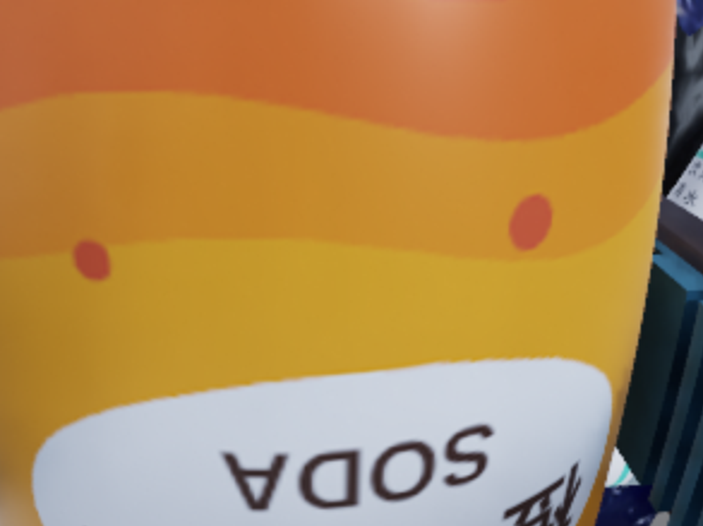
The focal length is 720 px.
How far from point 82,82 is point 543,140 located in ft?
0.07

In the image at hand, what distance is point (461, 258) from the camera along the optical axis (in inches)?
1.41

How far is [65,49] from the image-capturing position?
30mm

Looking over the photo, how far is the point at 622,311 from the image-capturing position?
4.7cm

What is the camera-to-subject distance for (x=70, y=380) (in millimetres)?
38

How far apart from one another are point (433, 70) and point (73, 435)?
2.9 centimetres

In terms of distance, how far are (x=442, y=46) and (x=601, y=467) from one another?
38mm

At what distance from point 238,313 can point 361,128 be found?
11 millimetres

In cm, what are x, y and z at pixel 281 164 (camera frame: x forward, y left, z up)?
(3.2, 0.3, 0.4)

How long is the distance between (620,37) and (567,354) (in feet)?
0.06

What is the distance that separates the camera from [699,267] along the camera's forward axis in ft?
0.19

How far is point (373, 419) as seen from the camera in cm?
3.8

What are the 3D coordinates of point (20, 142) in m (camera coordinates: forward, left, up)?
(0.033, 0.017, 0.006)

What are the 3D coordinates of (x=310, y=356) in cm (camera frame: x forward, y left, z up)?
(3.6, 0.2, -0.5)

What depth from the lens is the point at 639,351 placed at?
6.4cm

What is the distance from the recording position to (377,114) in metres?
0.03

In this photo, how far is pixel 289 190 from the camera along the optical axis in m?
0.03
